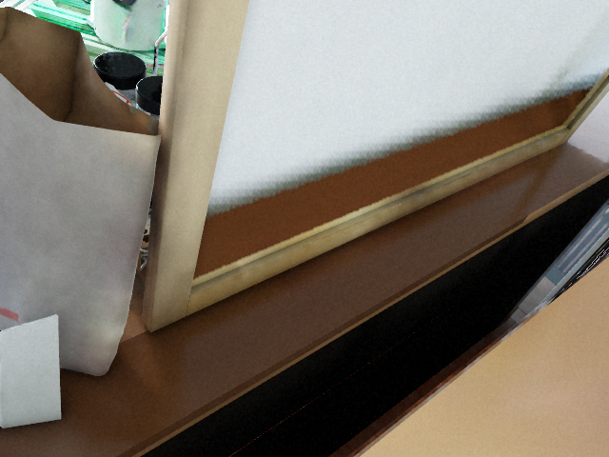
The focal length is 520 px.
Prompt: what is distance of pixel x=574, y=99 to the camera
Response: 0.907 m

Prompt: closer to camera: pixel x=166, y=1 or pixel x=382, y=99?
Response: pixel x=382, y=99

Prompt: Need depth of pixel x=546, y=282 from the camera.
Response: 2.111 m

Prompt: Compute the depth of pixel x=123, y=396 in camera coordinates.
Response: 0.500 m

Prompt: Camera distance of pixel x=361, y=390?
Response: 1.046 m

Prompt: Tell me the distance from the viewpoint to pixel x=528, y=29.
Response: 0.593 m

